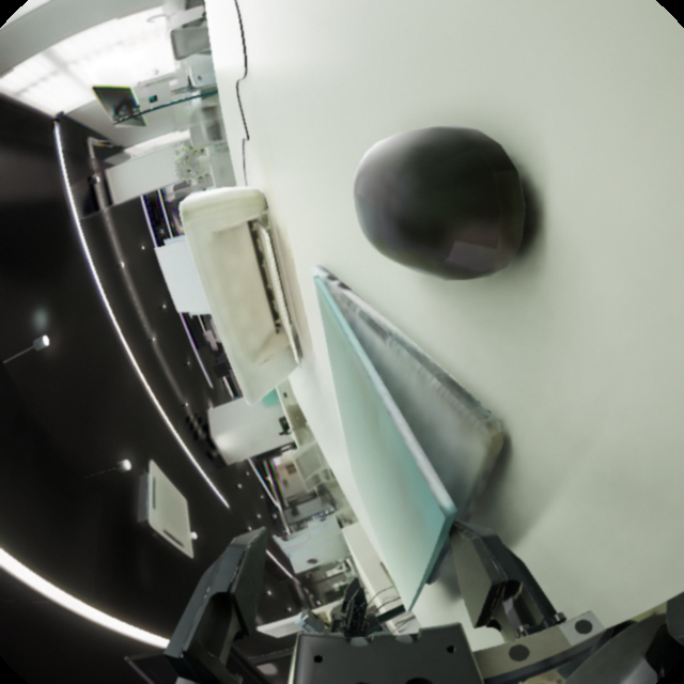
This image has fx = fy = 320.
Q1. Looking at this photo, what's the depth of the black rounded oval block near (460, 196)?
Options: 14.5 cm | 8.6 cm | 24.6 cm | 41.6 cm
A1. 8.6 cm

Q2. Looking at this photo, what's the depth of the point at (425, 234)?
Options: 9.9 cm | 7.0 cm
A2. 9.9 cm

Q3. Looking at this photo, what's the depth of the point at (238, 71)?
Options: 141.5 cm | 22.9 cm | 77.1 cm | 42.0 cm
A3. 42.0 cm

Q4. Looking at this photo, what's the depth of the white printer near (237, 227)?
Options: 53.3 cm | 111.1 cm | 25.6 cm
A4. 53.3 cm

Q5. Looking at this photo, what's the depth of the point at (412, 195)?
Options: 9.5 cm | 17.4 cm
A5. 9.5 cm

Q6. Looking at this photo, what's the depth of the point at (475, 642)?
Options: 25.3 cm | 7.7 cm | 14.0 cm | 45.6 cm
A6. 25.3 cm

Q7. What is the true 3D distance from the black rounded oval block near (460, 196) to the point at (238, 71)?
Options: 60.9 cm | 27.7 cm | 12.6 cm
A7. 60.9 cm

